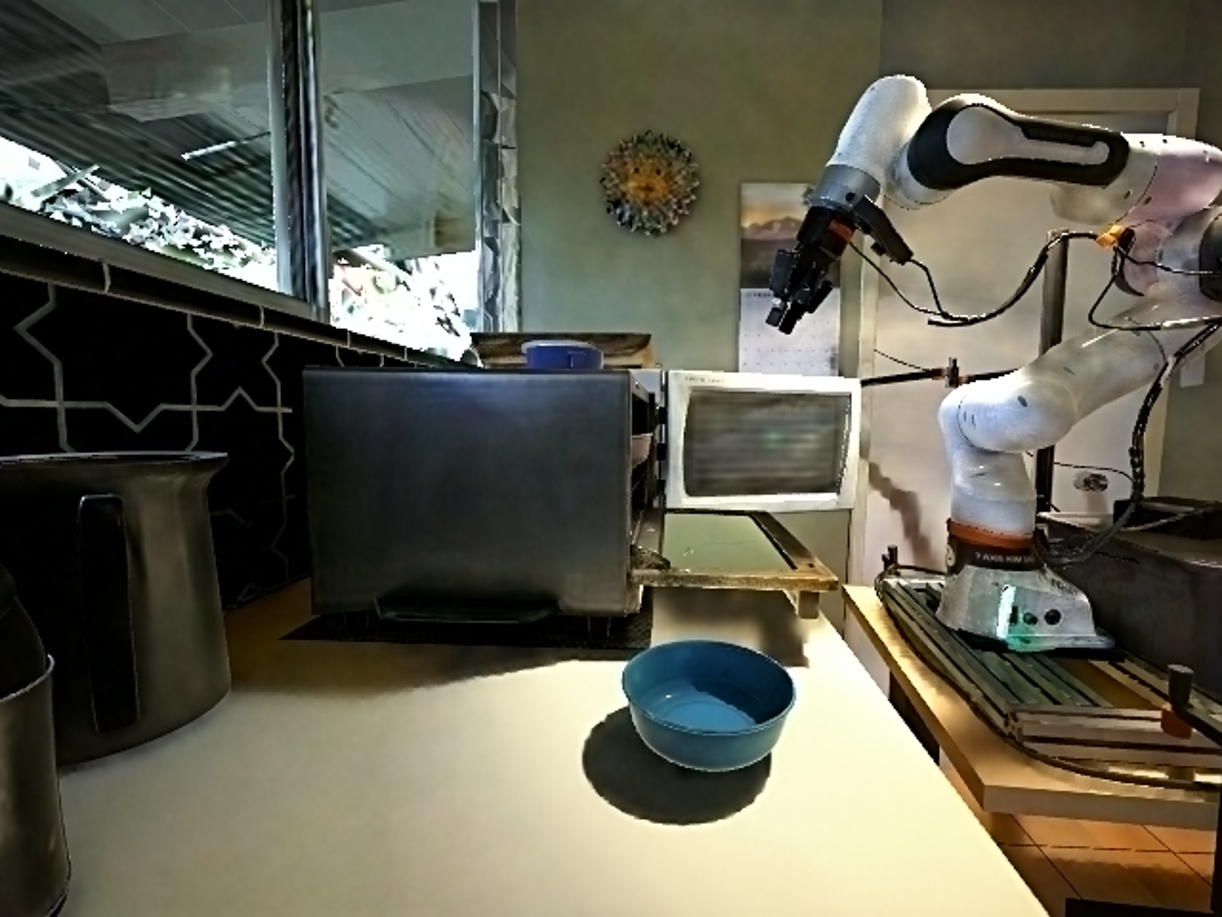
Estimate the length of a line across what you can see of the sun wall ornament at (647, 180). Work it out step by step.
True size ~ 28.2 cm
Edge pixels: (636, 230), (659, 135)
Size in the image = sqrt((659 - 636)**2 + (230 - 135)**2) = 98 px
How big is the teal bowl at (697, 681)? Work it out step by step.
True size ~ 10.0 cm
Edge pixels: (630, 705), (793, 705)
Size in the image = 793 - 630 = 163 px
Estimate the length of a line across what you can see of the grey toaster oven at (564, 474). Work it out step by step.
True size ~ 22.4 cm
Edge pixels: (563, 614), (566, 368)
Size in the image = sqrt((566 - 563)**2 + (614 - 368)**2) = 246 px
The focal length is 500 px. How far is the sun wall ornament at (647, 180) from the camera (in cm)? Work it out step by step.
Distance = focal length * true size / size in the image = 500 * 28.2 / 98 = 143.9 cm
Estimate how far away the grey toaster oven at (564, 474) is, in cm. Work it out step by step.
Distance = focal length * true size / size in the image = 500 * 22.4 / 246 = 45.5 cm
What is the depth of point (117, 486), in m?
0.301
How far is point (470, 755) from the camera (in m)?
0.315
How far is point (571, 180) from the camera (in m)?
1.516
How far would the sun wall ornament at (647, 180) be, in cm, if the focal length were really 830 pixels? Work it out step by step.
Distance = focal length * true size / size in the image = 830 * 28.2 / 98 = 238.8 cm
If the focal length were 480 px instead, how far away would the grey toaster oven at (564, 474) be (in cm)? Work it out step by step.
Distance = focal length * true size / size in the image = 480 * 22.4 / 246 = 43.7 cm
